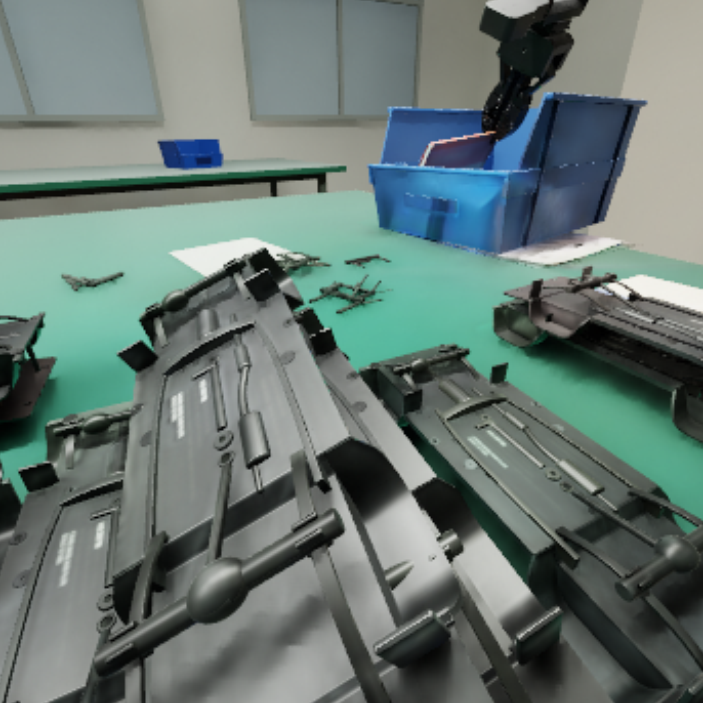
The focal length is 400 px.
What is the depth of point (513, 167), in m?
0.81
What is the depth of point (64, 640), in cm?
11.3
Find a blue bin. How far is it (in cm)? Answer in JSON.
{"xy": [542, 195], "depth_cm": 53.9}
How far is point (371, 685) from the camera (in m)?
0.06
